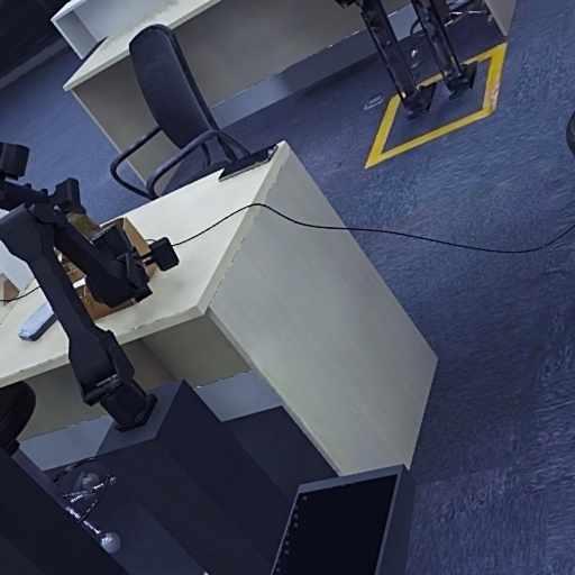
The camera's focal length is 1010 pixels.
which one closer to camera, point (435,462) or point (57,281)?
Answer: Point (57,281).
Work out how far the light grey box near (34,329) is from the camera's viewpoint.
Answer: 2.30 metres.
From where the camera stands, is point (207,172) or the black smartphone near (231,171) closer?
Answer: The black smartphone near (231,171).
Along the viewing direction, how far away is point (517,478)?
Answer: 2.16 metres.
The black smartphone near (231,171) from point (235,318), distance?
Answer: 0.50 metres.
i need the depth for point (235,318)
Answer: 2.02 metres.
depth from camera for point (310,286)
Answer: 2.27 metres.
